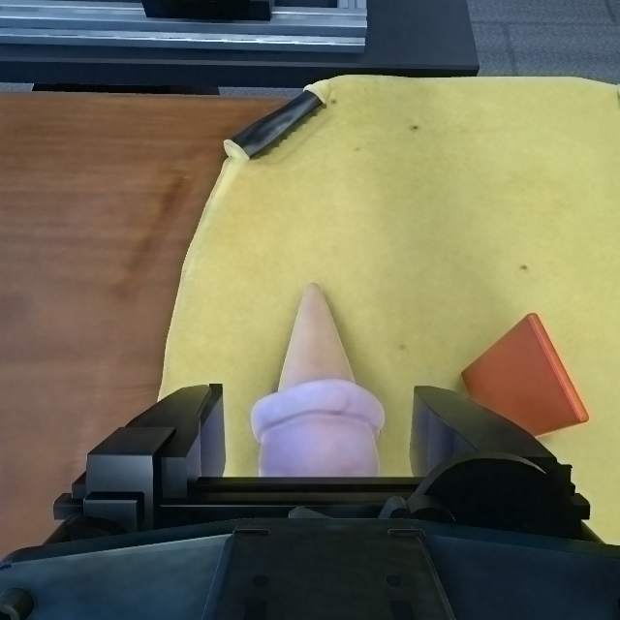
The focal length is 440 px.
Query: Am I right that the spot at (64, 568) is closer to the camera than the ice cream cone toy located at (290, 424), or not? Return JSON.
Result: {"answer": true}
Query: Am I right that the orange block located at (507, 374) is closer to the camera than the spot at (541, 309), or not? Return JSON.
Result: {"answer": true}
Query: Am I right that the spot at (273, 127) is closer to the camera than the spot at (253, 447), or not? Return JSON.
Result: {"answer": false}
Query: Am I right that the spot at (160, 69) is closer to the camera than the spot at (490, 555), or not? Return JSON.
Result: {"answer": false}
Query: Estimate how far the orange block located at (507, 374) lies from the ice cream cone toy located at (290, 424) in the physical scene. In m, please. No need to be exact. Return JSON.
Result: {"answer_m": 0.07}
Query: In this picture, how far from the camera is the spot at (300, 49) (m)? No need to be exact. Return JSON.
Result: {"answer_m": 0.32}
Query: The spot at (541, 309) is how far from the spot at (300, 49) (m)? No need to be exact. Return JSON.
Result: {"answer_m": 0.26}
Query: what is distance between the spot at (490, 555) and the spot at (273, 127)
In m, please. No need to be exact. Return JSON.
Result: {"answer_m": 0.19}
